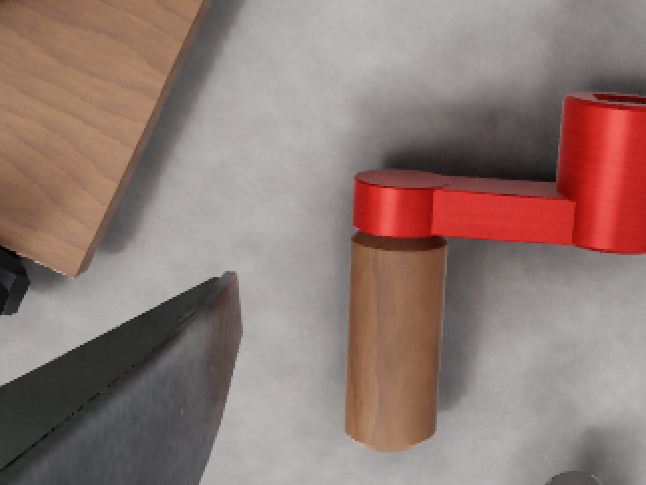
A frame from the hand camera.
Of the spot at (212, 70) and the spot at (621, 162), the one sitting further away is the spot at (212, 70).
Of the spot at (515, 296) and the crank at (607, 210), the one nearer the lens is the crank at (607, 210).
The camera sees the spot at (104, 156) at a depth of 0.178 metres.
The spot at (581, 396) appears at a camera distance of 0.192 metres.
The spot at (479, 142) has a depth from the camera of 0.182 metres.
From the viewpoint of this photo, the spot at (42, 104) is 0.177 metres away.
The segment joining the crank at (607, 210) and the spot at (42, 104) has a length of 0.094 metres.
